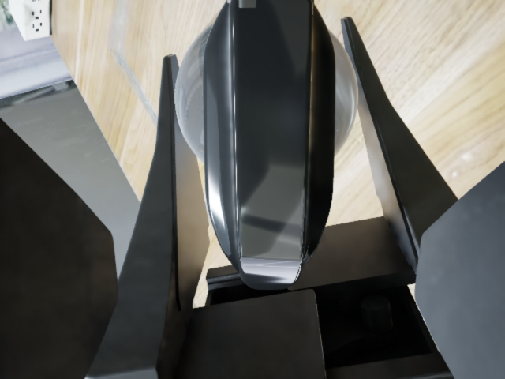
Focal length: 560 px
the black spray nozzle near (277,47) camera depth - 0.10 m.
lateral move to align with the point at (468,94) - Right by 0.12 m.
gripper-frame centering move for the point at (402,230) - Right by 0.04 m, down by 0.03 m.
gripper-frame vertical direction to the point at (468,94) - Down.
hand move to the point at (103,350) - Left by 0.04 m, down by 0.05 m, forward by 0.04 m.
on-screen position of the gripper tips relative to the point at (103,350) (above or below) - Above.
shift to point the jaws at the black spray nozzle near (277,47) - Right by 0.00 m, up by 0.03 m.
